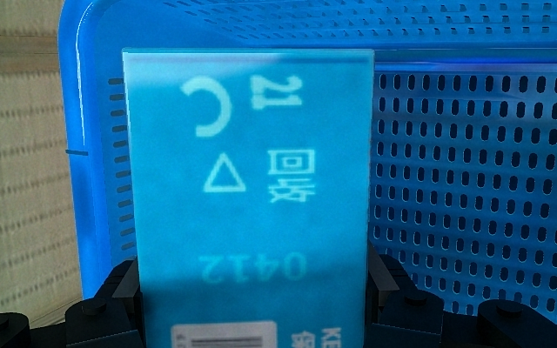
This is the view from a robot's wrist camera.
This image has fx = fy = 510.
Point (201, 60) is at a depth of 10.8 cm.
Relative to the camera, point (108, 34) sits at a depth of 23.7 cm.
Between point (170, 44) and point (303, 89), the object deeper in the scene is point (170, 44).
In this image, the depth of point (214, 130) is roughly 11.1 cm.
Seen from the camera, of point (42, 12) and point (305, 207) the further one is point (42, 12).
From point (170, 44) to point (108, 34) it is 3.6 cm.
